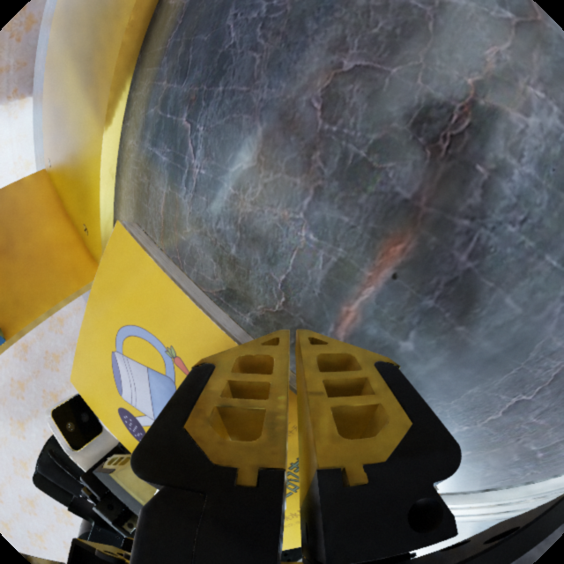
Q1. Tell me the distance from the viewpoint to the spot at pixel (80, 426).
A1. 150 millimeters, roughly.

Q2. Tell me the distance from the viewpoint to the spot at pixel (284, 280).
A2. 105 millimeters, roughly.

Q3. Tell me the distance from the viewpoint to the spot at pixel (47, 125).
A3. 159 millimeters, roughly.

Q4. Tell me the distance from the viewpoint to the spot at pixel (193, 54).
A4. 70 millimeters, roughly.

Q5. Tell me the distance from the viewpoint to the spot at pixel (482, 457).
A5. 91 millimeters, roughly.

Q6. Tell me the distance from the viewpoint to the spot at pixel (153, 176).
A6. 118 millimeters, roughly.

